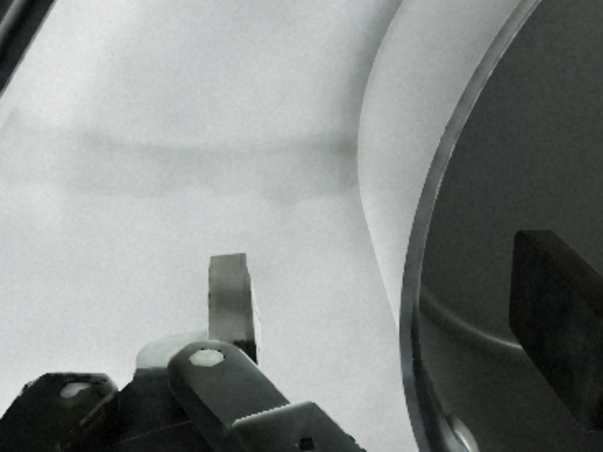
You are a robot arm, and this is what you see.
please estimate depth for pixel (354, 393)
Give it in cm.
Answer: 27.4
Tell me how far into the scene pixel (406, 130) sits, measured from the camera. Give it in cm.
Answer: 16.9
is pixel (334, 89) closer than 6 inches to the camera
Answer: no
